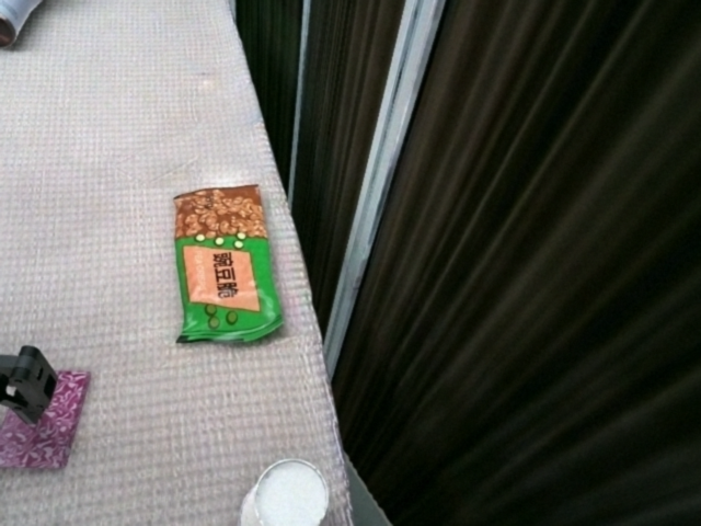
Query: Work out how far the spot at (653, 362) is from the camera's viewpoint. Answer in a sentence.
Result: Judging by eye, the spot at (653, 362) is 380 mm from the camera.
Query: Give the 3D distance separating the spot at (473, 386) and the pink patterned rectangular block at (89, 375). Answer in a sentence.
Result: Between the spot at (473, 386) and the pink patterned rectangular block at (89, 375), the distance is 385 mm.
Query: In this image, which is closer: the spot at (693, 375) or the pink patterned rectangular block at (89, 375)? Answer in a sentence.
Result: Between the pink patterned rectangular block at (89, 375) and the spot at (693, 375), the nearer to the camera turns out to be the spot at (693, 375).
Query: depth from camera for the spot at (340, 53)
Answer in a sentence.
Result: The distance between the lens and the spot at (340, 53) is 660 mm.
Query: At what distance from the camera does the spot at (216, 220) appear? Answer in a sentence.
Result: Relative to the camera, the spot at (216, 220) sits at a depth of 601 mm.
Query: Compute the depth of the spot at (473, 386) in camera coordinates. Answer in a sentence.
Result: The depth of the spot at (473, 386) is 582 mm.
Query: Depth to the spot at (200, 251), please. Answer in a sentence.
Result: The depth at the spot at (200, 251) is 575 mm.
